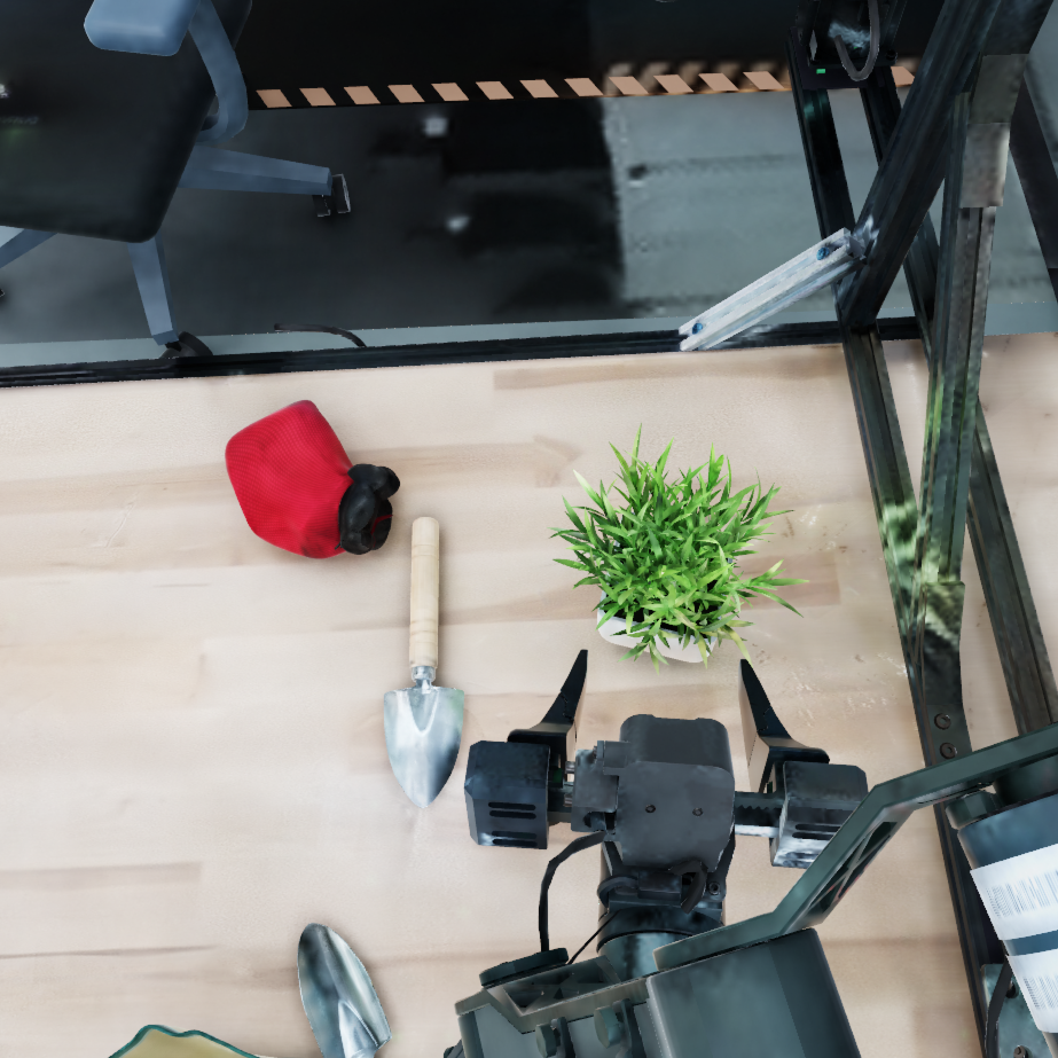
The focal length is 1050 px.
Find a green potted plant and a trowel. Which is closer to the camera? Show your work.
Green potted plant: pixel (665, 567), depth ≈ 51.3 cm
Trowel: pixel (431, 730), depth ≈ 60.3 cm
Depths: 51.3 < 60.3
Answer: green potted plant
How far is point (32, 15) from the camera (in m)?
1.535
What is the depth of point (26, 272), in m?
1.874
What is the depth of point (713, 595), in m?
0.521
